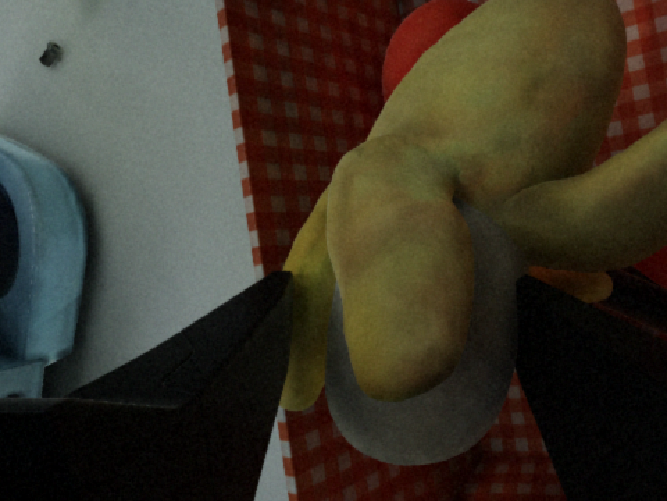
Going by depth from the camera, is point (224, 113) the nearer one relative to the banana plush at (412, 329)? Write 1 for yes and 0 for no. 0
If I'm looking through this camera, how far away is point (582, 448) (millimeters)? Roughly 76 mm from the viewpoint.
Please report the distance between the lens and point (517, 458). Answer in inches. Close to 7.8 in.
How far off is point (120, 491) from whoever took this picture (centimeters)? 4.3 cm from the camera.
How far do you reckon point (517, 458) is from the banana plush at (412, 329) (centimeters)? They're about 17.2 cm apart.
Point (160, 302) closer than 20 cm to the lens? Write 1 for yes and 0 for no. 0
